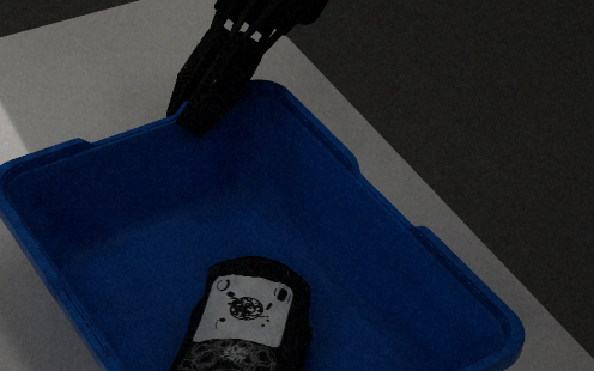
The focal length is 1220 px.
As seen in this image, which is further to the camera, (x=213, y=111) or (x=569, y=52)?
(x=569, y=52)

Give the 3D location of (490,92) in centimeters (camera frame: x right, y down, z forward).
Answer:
(36.6, -17.6, 230.4)

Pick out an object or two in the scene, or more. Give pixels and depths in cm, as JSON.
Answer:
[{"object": "black packet", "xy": [220, 356], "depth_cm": 78.9}]

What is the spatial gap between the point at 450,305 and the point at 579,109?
1550 mm

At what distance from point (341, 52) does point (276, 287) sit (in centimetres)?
158.7

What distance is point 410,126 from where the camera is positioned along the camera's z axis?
221.7 cm

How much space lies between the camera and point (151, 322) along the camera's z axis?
0.849 meters

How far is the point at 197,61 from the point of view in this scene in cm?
92.9

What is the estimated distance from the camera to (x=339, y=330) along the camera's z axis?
850 mm

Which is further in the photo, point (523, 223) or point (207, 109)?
point (523, 223)

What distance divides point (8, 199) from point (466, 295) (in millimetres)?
318

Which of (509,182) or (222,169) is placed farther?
(509,182)

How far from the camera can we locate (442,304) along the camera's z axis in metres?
0.807

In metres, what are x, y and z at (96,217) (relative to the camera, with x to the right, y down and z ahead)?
(-0.147, 0.023, 0.900)

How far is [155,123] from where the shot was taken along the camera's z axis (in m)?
0.907

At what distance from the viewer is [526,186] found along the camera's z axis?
6.902 feet

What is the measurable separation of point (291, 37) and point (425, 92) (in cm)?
30.4

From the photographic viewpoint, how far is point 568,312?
6.172 ft
